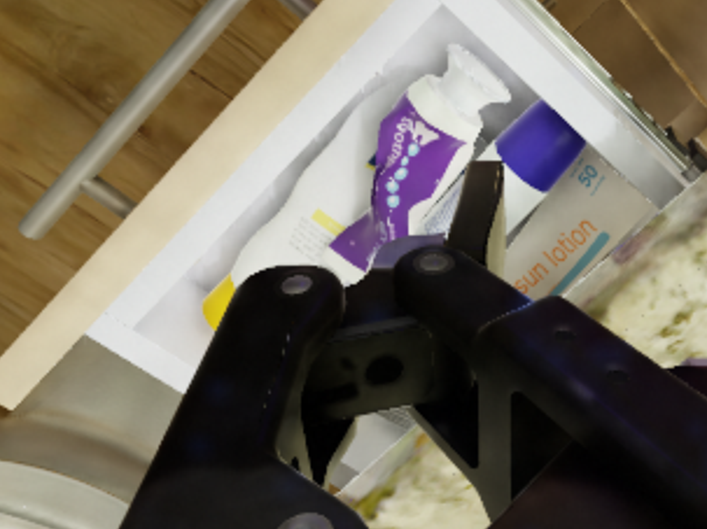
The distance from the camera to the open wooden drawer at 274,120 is 31.1 cm.
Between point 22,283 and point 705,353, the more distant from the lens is point 22,283.
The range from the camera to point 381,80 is 38.2 cm.
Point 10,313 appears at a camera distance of 139.3 cm.
